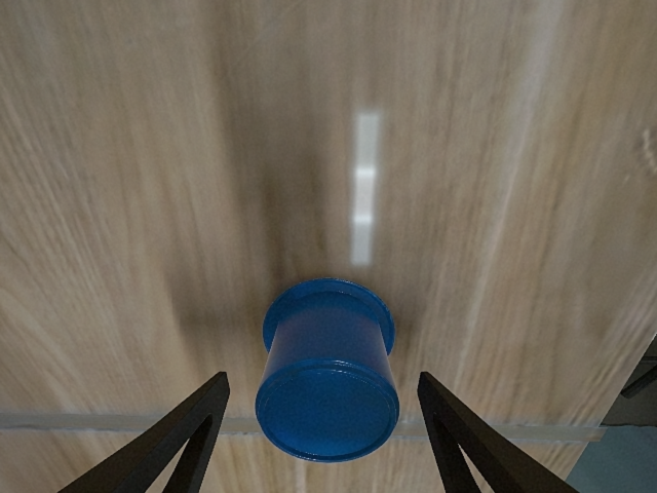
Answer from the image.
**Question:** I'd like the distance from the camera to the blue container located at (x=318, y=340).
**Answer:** The depth of the blue container located at (x=318, y=340) is 8.6 cm.

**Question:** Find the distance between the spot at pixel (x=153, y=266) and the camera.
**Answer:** The distance between the lens and the spot at pixel (x=153, y=266) is 11.8 cm.

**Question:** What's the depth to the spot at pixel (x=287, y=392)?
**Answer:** The depth of the spot at pixel (x=287, y=392) is 8.2 cm.

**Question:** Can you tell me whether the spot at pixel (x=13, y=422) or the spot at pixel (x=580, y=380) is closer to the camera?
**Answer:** Between the spot at pixel (x=13, y=422) and the spot at pixel (x=580, y=380), the one that comes first in depth is the spot at pixel (x=580, y=380).

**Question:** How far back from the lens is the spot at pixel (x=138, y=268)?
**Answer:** From the viewpoint of this photo, the spot at pixel (x=138, y=268) is 11.9 cm away.

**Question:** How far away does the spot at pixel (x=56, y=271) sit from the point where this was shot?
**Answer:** Along the camera's viewing axis, the spot at pixel (x=56, y=271) is 12.0 cm out.

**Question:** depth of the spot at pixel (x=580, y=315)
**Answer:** The distance between the camera and the spot at pixel (x=580, y=315) comes out to 12.5 cm.

